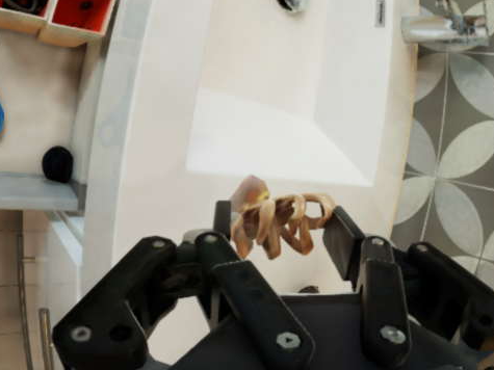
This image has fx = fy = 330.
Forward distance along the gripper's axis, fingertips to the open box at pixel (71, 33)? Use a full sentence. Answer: Counting only the direction the gripper points, the open box at pixel (71, 33) is ahead of the jaw tips by 0.205 m.
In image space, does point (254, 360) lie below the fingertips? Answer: Yes.
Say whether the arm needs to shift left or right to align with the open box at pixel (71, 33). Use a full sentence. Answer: The side of the gripper that the open box at pixel (71, 33) is on is the left.
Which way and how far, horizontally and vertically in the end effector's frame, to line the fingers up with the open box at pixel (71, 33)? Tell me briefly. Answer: Go 0.203 m left and 0.123 m up.
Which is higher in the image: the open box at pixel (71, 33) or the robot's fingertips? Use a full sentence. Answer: In the image, the open box at pixel (71, 33) appears higher than the robot's fingertips.
